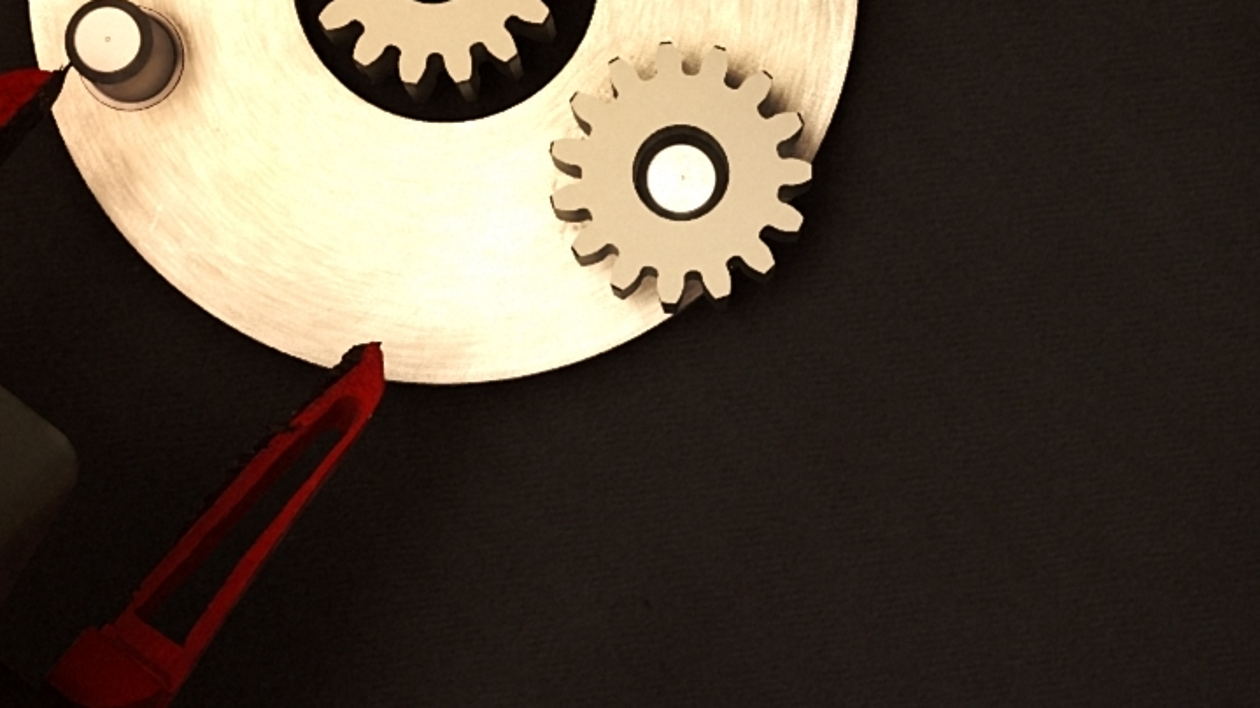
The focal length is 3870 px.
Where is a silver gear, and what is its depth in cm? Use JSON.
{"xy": [691, 251], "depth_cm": 61.5}
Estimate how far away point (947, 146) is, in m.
0.652
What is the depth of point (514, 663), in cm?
64.1
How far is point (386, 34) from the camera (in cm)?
62.3
